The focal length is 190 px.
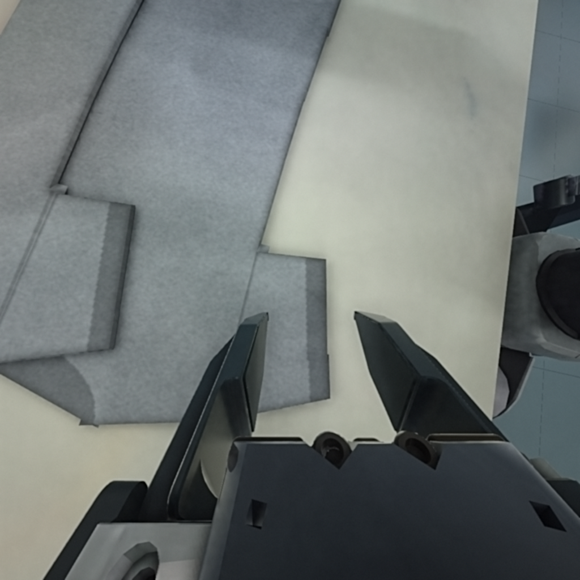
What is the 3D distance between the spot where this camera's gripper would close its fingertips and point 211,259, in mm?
79

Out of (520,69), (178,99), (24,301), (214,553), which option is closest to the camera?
(214,553)

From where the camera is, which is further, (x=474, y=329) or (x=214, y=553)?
(x=474, y=329)

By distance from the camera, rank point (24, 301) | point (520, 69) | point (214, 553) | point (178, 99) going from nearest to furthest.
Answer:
point (214, 553) → point (24, 301) → point (178, 99) → point (520, 69)

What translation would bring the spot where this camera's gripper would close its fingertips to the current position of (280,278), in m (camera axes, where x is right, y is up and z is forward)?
(-0.020, 0.017, 0.030)

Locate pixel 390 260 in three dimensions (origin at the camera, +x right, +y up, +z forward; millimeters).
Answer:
(75, 22, 145)

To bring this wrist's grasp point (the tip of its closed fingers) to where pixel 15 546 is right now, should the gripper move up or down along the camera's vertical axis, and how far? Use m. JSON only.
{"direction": "down", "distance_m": 0.140}

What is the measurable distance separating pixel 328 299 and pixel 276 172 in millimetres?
101

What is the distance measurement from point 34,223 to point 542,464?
0.241 m

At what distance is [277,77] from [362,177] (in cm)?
10.4

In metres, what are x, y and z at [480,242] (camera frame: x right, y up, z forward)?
(0.148, 0.037, 0.151)

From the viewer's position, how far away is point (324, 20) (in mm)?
162

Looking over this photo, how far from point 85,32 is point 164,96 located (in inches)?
2.87

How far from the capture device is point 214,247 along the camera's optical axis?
134 millimetres

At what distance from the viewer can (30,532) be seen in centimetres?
11.4

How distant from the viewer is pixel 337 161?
0.500 feet

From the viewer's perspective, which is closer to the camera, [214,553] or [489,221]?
[214,553]

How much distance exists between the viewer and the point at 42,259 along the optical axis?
0.404 feet

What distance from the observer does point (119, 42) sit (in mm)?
146

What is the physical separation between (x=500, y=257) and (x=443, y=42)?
0.197 metres

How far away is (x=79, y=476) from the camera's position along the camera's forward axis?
0.119 metres

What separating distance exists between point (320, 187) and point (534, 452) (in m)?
1.564

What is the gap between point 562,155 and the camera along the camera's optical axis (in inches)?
42.85

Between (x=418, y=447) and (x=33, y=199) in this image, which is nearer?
(x=418, y=447)

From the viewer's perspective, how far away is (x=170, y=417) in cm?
12.0

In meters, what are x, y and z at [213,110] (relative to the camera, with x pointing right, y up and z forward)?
(-0.058, 0.136, 0.146)

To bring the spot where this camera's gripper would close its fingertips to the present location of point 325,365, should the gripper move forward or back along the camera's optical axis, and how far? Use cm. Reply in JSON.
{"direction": "forward", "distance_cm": 2.5}
